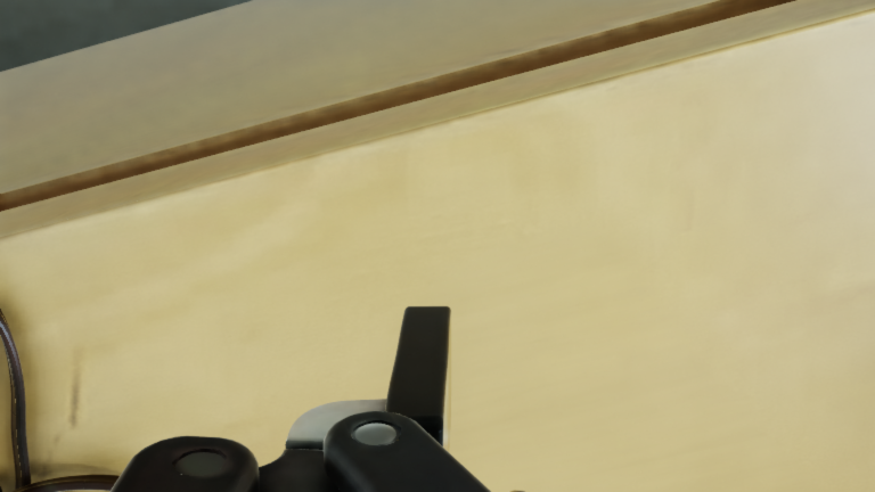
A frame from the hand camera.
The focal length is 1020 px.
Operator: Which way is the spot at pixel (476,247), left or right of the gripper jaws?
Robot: left
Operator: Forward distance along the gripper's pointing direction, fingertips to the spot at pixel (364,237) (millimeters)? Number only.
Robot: 74
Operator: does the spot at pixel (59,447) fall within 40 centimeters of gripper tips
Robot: yes
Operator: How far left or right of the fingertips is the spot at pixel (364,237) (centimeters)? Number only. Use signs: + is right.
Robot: -5.8
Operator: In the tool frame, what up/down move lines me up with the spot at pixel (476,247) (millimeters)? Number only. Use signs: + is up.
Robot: -10
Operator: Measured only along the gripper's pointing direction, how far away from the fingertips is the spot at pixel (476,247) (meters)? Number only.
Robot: 0.076
